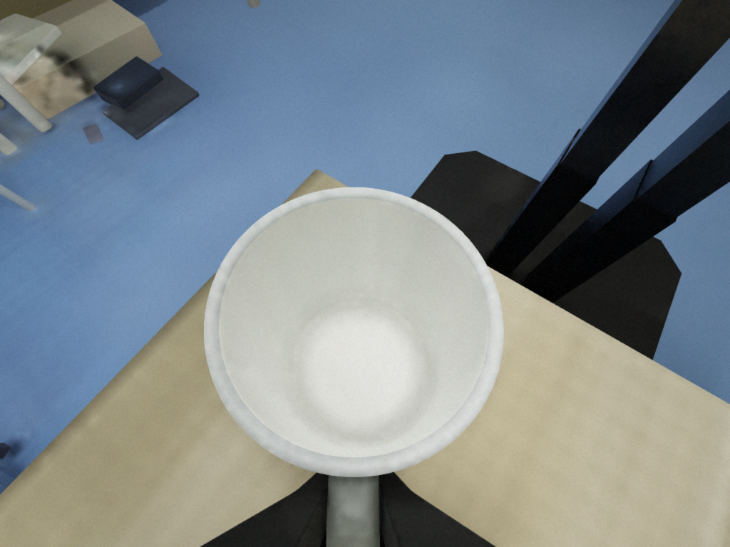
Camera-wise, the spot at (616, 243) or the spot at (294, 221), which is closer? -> the spot at (294, 221)
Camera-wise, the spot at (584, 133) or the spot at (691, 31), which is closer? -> the spot at (691, 31)
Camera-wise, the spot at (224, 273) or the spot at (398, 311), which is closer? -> the spot at (224, 273)
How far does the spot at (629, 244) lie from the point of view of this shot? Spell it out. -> four hundred forty-five millimetres
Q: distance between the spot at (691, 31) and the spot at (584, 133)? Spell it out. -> one hundred thirteen millimetres
